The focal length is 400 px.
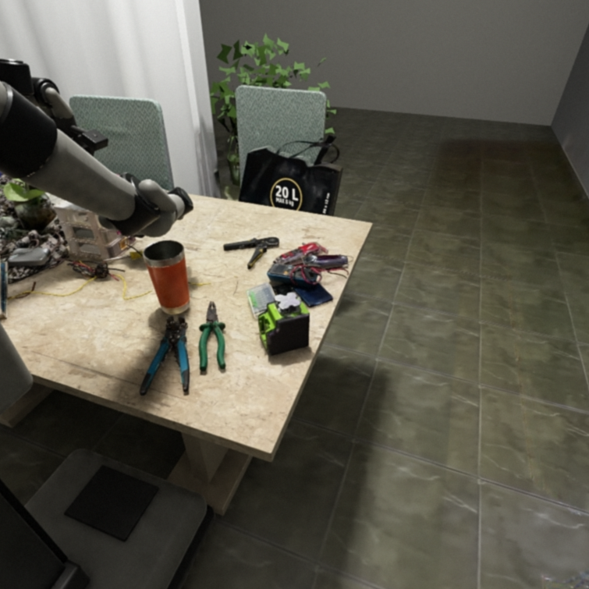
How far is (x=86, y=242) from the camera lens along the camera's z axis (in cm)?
110.1

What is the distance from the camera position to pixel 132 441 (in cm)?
146.1

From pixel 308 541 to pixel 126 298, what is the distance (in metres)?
0.892

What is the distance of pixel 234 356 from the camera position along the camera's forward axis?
2.728ft

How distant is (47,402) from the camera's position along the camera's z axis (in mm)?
1598

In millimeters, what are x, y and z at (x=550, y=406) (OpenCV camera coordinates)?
(1030, 449, 1598)

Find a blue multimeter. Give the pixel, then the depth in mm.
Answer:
(283,271), 1024 mm

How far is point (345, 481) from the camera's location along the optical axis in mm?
1345

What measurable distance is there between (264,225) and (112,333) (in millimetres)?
603

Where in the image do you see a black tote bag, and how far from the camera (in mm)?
(266, 165), 1709 mm

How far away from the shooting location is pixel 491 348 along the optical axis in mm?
1859

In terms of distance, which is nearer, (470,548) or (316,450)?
(470,548)

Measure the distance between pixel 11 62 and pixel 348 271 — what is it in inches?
33.93

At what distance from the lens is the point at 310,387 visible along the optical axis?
166.8 centimetres

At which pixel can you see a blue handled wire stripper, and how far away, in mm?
[172,340], 843 mm

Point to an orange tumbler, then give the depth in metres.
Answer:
(158,266), 0.843 metres

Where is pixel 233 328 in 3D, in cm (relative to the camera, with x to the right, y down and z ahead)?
(-13.8, 7.6, 90.3)

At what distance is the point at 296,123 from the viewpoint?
1.661 m

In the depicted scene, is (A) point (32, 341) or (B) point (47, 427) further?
(B) point (47, 427)

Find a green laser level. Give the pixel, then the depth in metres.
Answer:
(282, 337), 0.809 metres

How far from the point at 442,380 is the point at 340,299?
932 millimetres

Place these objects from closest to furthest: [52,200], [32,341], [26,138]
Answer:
[26,138], [32,341], [52,200]
